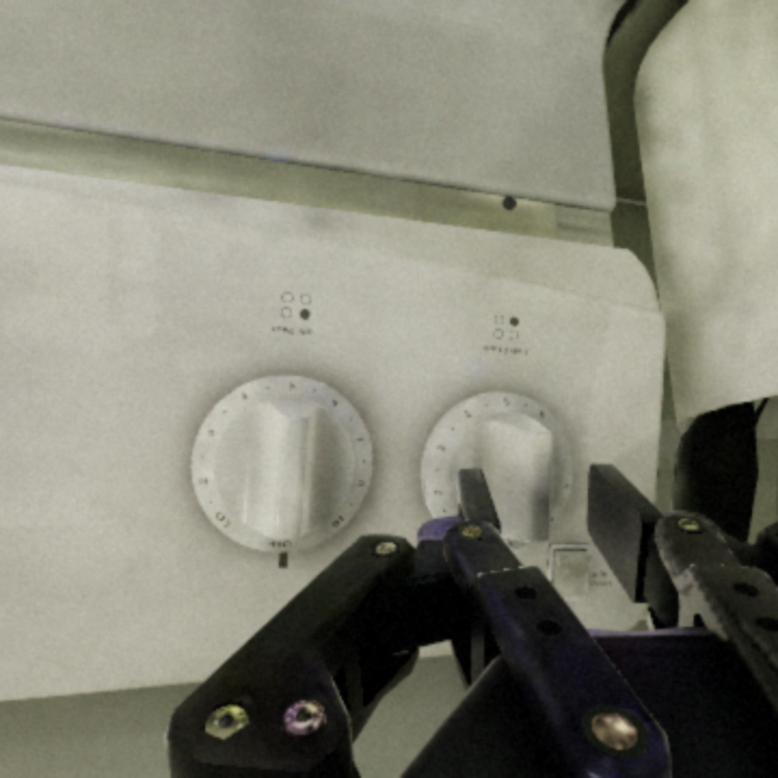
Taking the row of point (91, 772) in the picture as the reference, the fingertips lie above it.
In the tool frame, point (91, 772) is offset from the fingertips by 168 mm to the left, 140 mm down and 31 mm forward.
